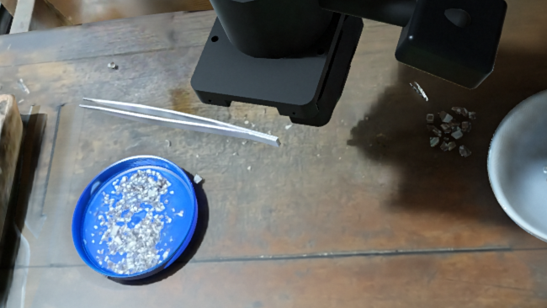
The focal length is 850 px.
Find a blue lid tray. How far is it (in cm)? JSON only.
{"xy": [188, 200], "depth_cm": 54.2}
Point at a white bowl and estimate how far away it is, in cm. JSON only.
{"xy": [516, 166], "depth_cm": 48.2}
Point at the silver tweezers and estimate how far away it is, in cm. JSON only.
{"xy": [211, 127], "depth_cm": 55.6}
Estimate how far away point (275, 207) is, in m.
0.53
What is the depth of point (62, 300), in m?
0.53
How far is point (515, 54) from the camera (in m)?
0.54
